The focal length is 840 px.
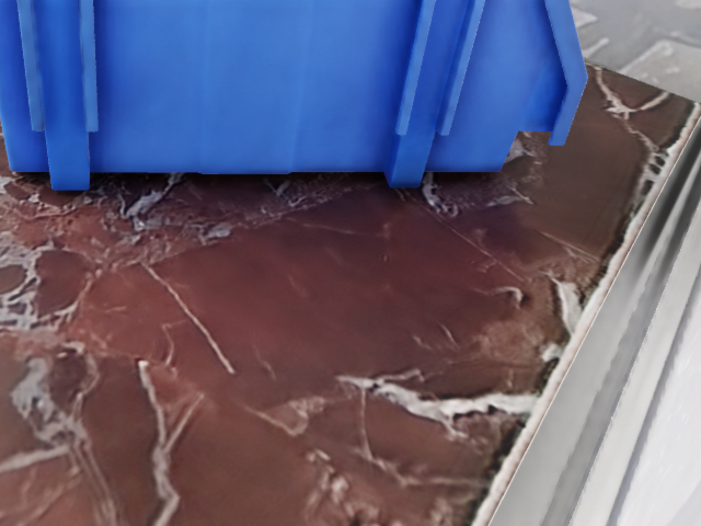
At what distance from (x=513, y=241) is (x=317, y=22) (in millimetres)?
117

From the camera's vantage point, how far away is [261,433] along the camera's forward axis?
0.249 meters

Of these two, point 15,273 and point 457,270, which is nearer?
point 15,273

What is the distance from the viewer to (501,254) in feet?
1.095

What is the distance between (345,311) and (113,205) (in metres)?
0.100

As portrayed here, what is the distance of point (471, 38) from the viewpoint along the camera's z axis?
30.9cm

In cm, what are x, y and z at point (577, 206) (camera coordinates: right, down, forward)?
(10.0, -2.5, 36.9)

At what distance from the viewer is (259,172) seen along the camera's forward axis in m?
0.345

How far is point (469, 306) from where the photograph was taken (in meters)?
0.307

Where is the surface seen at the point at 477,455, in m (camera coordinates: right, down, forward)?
(0.038, 0.058, 0.254)

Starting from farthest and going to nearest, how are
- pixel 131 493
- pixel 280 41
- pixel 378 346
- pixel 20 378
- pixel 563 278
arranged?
pixel 563 278 → pixel 280 41 → pixel 378 346 → pixel 20 378 → pixel 131 493

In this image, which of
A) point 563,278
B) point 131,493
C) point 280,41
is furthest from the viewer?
point 563,278

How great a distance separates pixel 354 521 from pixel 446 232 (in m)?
0.142

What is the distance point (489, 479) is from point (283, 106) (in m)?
0.162

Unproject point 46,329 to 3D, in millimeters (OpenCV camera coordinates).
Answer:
(-96, 21, 268)

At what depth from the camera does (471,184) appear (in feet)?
1.215

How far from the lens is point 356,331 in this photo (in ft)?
0.945

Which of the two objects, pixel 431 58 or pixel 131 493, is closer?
pixel 131 493

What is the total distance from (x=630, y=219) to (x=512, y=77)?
0.277 ft

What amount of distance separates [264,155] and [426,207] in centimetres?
7.1

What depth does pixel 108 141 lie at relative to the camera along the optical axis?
32.2 centimetres

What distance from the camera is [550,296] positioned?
0.318 m
